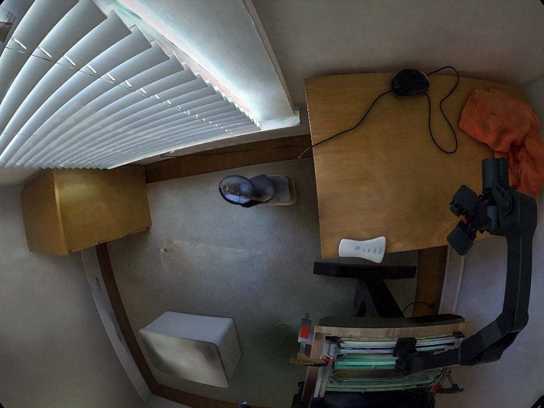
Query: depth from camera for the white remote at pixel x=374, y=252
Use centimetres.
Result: 53.0
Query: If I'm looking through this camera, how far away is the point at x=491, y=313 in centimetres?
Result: 67.3
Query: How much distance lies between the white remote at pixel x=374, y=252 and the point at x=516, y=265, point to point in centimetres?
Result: 34.8
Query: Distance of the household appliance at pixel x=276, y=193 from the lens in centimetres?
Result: 117.5
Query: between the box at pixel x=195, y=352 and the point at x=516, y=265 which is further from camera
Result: box at pixel x=195, y=352
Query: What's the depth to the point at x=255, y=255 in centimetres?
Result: 142.8
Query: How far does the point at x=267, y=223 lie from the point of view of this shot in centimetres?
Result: 139.1
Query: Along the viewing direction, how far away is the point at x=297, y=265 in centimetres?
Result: 138.0
